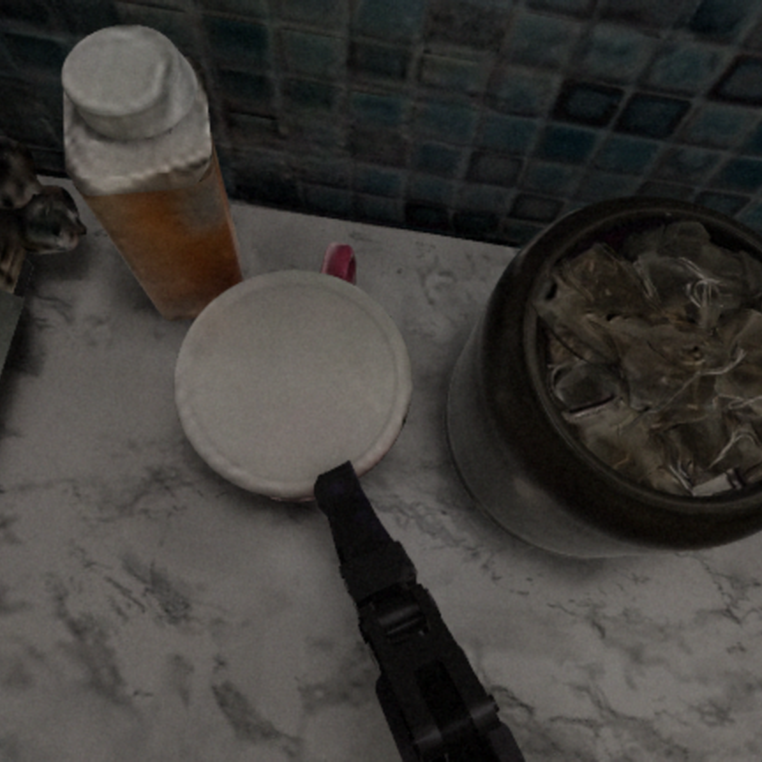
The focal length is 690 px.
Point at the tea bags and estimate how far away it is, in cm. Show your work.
Position in the image: (658, 387)
Edge pixels: (664, 317), (687, 423)
Apparent size = √((687 − 664)² + (423 − 317)²) = 108 px
Real size ≈ 4.5 cm
Distance = focal length × real size / apparent size = 690 × 4.5 / 108 = 28.8 cm
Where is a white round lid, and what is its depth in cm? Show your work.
Position in the image: (343, 360)
Edge pixels: (181, 428), (402, 338)
Apparent size = √((402 − 181)² + (428 − 338)²) = 239 px
Real size ≈ 11.2 cm
Distance = focal length × real size / apparent size = 690 × 11.2 / 239 = 32.3 cm
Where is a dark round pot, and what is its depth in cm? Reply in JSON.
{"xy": [538, 466], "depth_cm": 28.2}
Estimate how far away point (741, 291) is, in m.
0.306
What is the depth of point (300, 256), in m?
0.444
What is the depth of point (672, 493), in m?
0.287
